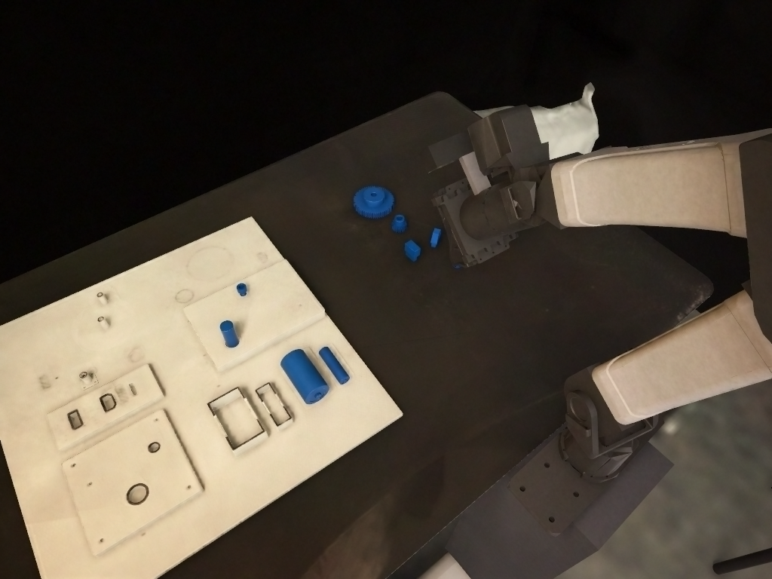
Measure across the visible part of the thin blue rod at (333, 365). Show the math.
Actual size ≈ 5.2 cm
Endpoints: (321, 348), (346, 382)
Apparent size = √((346 - 321)² + (382 - 348)²) = 42 px
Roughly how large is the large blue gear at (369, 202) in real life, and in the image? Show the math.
Actual size ≈ 6.2 cm
Endpoints: (353, 202), (394, 202)
Apparent size = 394 - 353 = 41 px
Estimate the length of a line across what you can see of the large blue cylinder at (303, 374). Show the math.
Actual size ≈ 6.6 cm
Endpoints: (289, 352), (320, 399)
Apparent size = √((320 - 289)² + (399 - 352)²) = 56 px
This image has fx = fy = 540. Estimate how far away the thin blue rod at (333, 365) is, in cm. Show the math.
Depth = focal length × actual size / apparent size = 540 × 5.2 / 42 = 66.9 cm
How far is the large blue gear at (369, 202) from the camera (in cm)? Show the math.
Depth = focal length × actual size / apparent size = 540 × 6.2 / 41 = 81.7 cm
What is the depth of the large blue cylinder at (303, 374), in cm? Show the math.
Depth = focal length × actual size / apparent size = 540 × 6.6 / 56 = 63.6 cm
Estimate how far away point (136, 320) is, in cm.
69.1
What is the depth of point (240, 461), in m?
0.586
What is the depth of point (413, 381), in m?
0.659
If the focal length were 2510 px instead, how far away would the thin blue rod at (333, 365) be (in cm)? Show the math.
Depth = focal length × actual size / apparent size = 2510 × 5.2 / 42 = 310.8 cm
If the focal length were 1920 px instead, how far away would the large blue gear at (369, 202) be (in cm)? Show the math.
Depth = focal length × actual size / apparent size = 1920 × 6.2 / 41 = 290.3 cm
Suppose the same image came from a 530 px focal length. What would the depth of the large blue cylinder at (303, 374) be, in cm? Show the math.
Depth = focal length × actual size / apparent size = 530 × 6.6 / 56 = 62.5 cm
